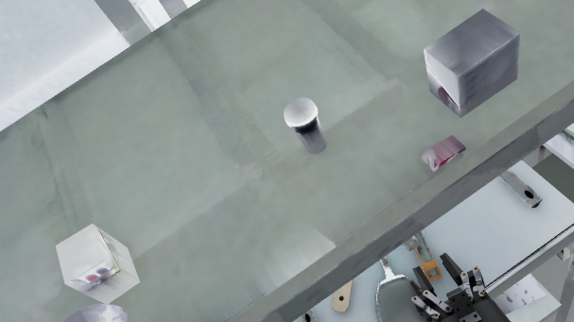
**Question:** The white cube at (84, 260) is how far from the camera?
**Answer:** 50.6 centimeters

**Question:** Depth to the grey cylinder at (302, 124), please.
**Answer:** 51.4 centimeters

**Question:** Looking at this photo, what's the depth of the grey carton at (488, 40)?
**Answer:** 48.8 centimeters

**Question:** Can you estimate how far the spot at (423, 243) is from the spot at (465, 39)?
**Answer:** 47.9 centimeters

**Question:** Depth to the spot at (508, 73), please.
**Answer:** 51.9 centimeters

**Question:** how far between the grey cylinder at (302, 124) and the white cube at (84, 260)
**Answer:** 25.6 centimeters

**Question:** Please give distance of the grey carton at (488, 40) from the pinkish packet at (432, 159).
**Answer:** 12.7 centimeters

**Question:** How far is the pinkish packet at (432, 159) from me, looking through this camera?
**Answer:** 50.8 centimeters

